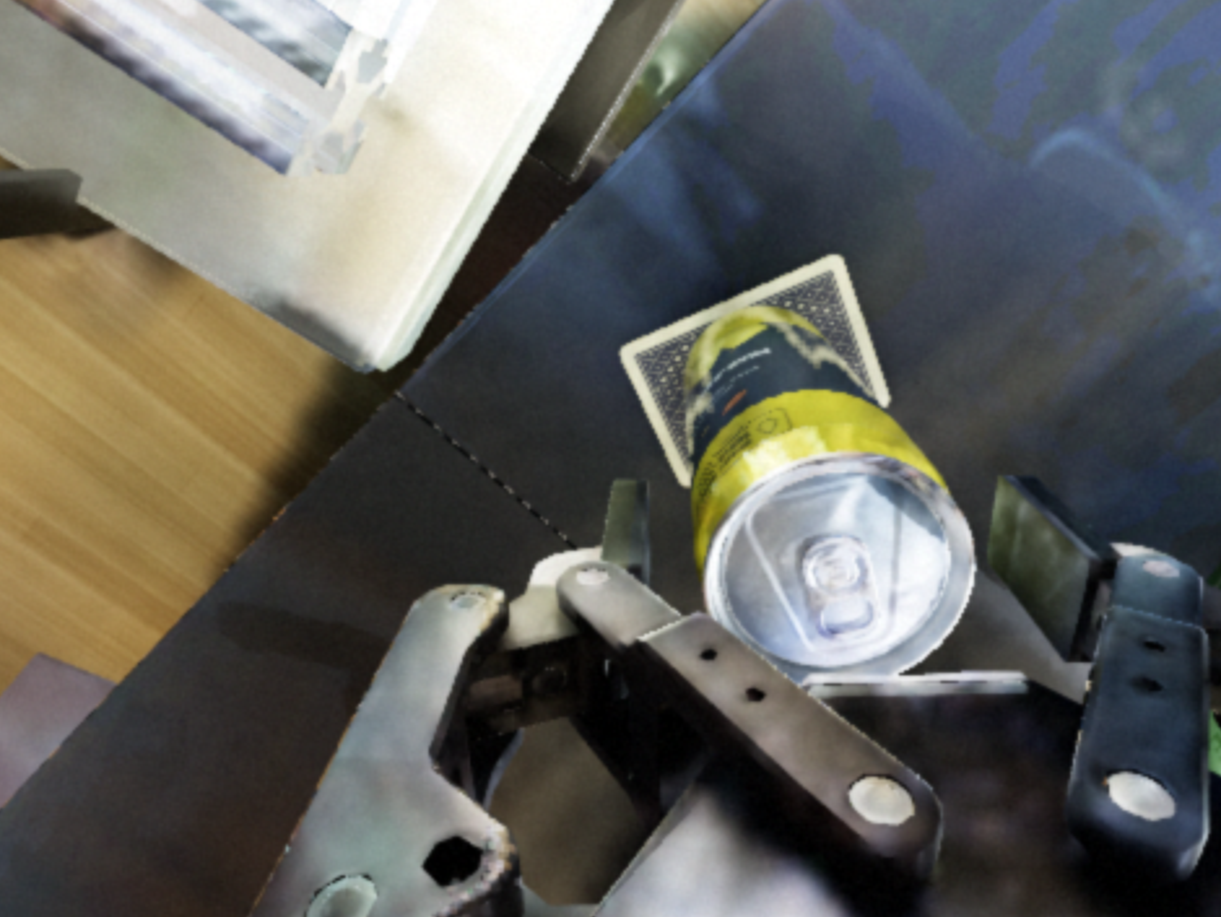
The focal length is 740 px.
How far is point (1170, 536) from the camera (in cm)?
31.3
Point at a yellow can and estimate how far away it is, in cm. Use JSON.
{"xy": [830, 471], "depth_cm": 14.0}
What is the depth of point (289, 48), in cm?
16.4
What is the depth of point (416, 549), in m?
0.31
